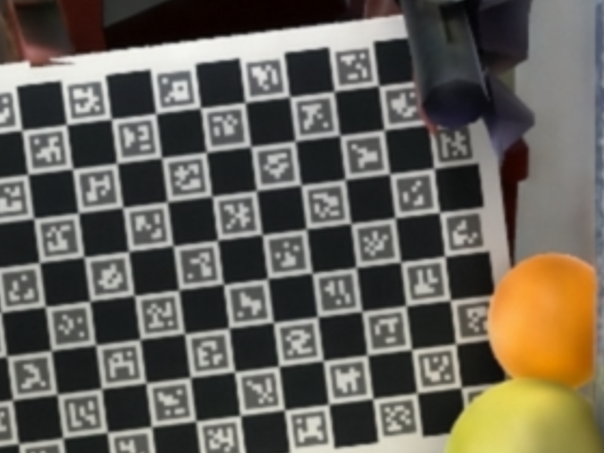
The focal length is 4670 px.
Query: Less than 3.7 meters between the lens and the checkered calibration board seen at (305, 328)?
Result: Yep.
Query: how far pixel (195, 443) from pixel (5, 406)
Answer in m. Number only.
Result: 0.09
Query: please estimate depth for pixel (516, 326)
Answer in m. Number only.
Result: 2.10
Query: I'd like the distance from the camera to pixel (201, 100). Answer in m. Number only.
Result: 2.11
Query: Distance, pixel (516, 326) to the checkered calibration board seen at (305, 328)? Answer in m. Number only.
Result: 0.10
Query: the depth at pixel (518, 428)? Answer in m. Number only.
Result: 2.08
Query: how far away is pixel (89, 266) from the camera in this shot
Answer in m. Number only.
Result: 2.12
